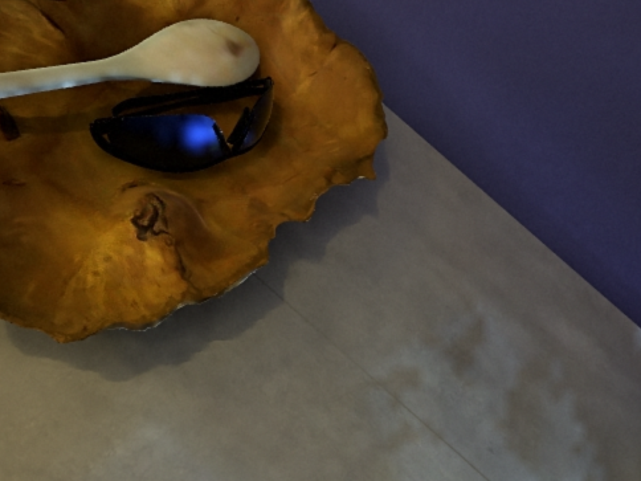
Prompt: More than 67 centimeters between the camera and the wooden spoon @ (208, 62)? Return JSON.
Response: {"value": false}

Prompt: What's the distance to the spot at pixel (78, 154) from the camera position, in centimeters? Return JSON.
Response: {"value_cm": 30.3}

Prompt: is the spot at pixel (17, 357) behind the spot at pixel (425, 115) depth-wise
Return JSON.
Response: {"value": false}

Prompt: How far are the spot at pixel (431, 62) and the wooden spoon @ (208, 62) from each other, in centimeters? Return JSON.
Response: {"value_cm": 19.2}

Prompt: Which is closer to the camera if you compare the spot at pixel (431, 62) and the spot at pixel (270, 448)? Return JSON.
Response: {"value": "spot at pixel (270, 448)"}

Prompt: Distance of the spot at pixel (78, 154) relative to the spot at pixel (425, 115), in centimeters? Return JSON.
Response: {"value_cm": 29.6}

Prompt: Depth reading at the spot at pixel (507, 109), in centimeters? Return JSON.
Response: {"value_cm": 41.9}

